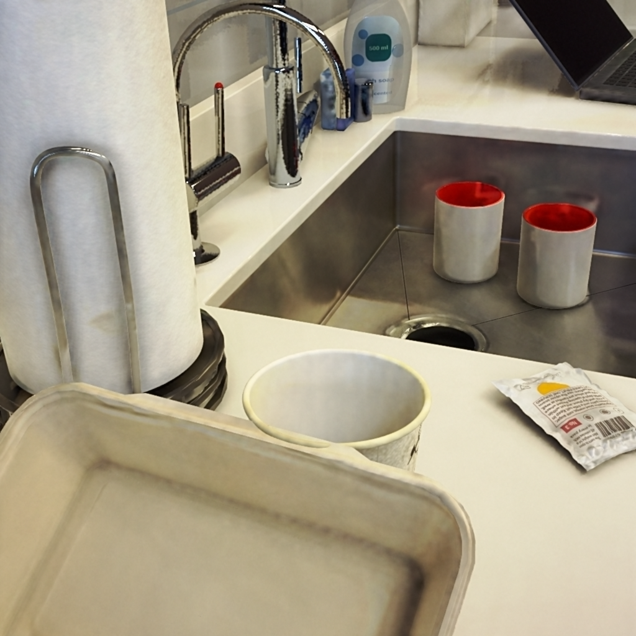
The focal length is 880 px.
From the viewpoint of this photo, the mug at pixel (471, 208) is 42.1 inches away.
The surface at (58, 74) is at a depth of 18.2 inches.
The distance from the camera to the white packet at pixel (566, 412) exceeds that to the paper towel holder at pixel (51, 270) by 3.1 inches.
When the surface at (472, 84) and the surface at (482, 568) are compared by distance to the camera, the closer is the surface at (482, 568).
The surface at (255, 470) appears at a camera distance of 16.1 inches.
Seen from the camera, the surface at (499, 133) lies further off than the surface at (235, 252) by about 12.5 inches.
